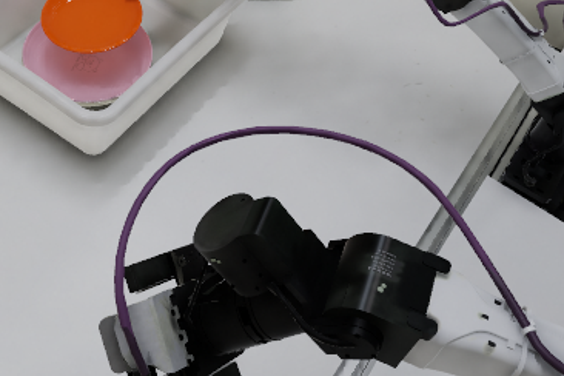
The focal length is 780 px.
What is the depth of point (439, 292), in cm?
55.1
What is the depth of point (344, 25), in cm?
136.4
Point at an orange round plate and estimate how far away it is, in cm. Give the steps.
Pixel: (88, 8)
Endpoints: (43, 28), (139, 4)
Span in pixels = √((139 - 43)² + (28 - 4)²) = 99 px
True span ≈ 15.1 cm
Distance = focal length × true span / span in pixels = 780 × 15.1 / 99 = 119.0 cm
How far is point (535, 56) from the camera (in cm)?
105.6
